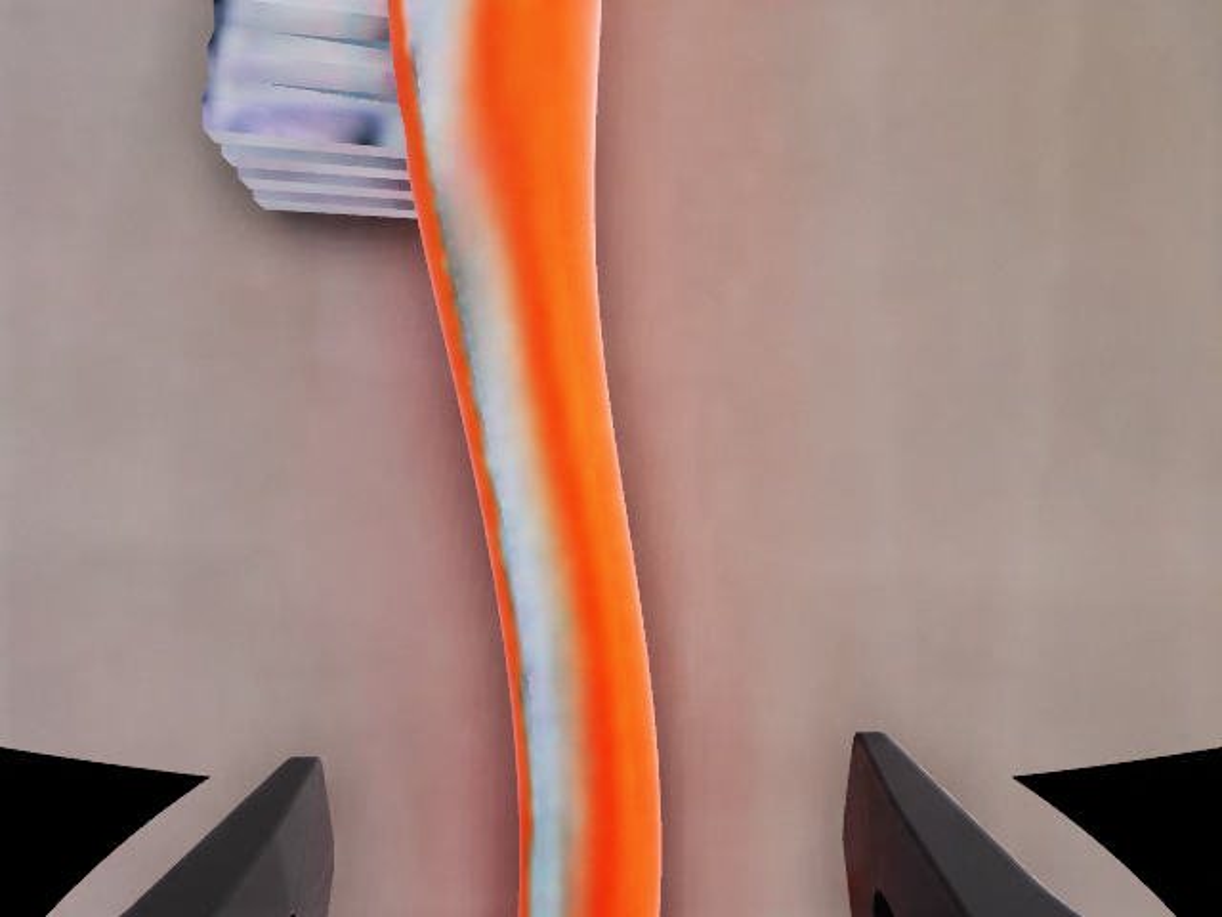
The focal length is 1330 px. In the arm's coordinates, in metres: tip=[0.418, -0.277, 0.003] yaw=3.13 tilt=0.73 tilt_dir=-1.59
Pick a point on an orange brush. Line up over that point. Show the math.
Orange brush: at (512, 167)
Going straight down, the gripper lands at: (588, 787)
Offset right in the picture ≈ -0.008 m
Offset up in the picture ≈ 0.065 m
Picture right, in the arm's axes = (cos(yaw), sin(yaw)) = (cos(3.13), sin(3.13)) = (-1.000, 0.012)
Picture up, in the arm's axes = (-sin(yaw), cos(yaw)) = (-0.012, -1.000)
Move = offset right × picture right + offset up × picture up = -0.008 × (-1.000, 0.012) + 0.065 × (-0.012, -1.000) = (0.007, -0.065) m
New position = tip + move = (0.418, -0.277) + (0.007, -0.065) = (0.425, -0.342) m
Distance to move = √(0.007² + (-0.065)²) = 0.065 m
Lined up already (within 0.02 m)? 0.065 ≥ 0.02, so no
